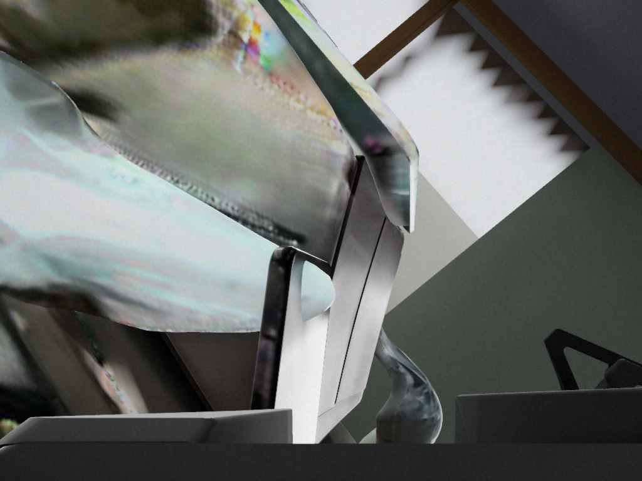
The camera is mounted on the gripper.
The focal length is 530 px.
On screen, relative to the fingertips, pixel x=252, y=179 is higher.
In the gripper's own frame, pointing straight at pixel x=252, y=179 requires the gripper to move up.
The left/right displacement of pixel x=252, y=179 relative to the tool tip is 4.4 cm left.
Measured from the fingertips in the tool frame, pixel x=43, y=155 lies 12.8 cm left, 7.1 cm up and 10.9 cm forward.
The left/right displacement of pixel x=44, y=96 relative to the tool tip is 12.6 cm left.
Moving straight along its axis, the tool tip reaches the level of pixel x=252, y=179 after 13.8 cm.
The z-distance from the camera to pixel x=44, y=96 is 22.0 cm.
